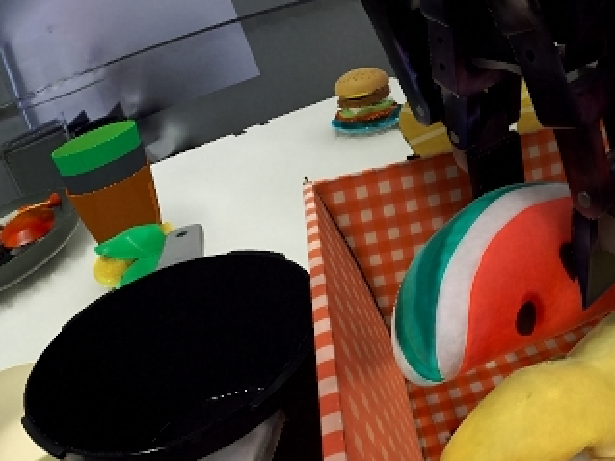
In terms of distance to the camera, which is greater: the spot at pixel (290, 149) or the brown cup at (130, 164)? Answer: spot at pixel (290, 149)
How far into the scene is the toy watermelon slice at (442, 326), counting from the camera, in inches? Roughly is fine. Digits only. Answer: 5
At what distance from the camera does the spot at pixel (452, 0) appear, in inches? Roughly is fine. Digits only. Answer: 4
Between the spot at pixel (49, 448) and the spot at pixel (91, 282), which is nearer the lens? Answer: spot at pixel (49, 448)
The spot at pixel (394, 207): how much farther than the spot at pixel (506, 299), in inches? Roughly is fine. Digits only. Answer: 3
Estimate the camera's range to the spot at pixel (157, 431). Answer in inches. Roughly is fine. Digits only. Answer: 8
